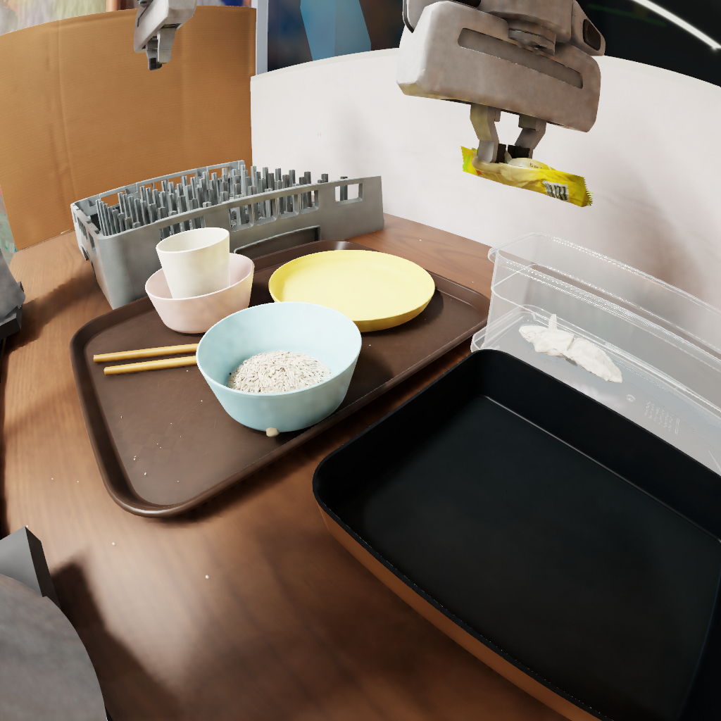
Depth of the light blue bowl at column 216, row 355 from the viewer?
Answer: 27.7 cm
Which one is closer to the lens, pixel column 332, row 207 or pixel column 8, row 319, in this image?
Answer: pixel column 8, row 319
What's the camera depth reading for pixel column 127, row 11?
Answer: 53.8 cm
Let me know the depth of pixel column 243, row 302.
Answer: 36.4 cm
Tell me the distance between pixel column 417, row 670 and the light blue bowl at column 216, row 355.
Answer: 25.0 cm
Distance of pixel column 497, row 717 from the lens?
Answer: 11.1 cm
